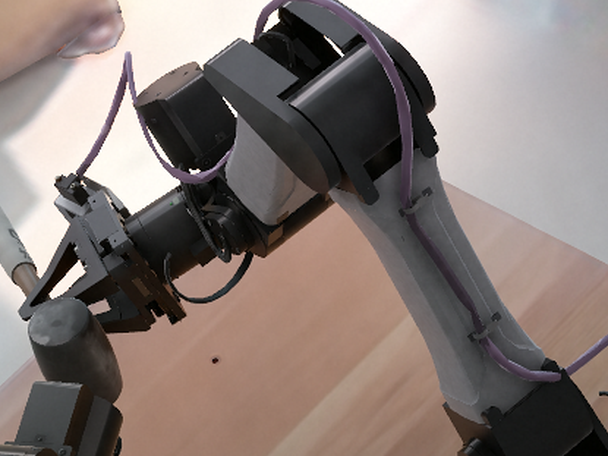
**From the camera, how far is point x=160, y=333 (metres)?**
2.42 metres

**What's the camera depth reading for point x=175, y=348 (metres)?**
2.40 metres

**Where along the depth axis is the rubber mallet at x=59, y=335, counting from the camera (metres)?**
2.19 metres

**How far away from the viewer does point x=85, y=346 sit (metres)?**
2.20 metres

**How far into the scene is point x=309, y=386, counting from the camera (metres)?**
2.34 metres

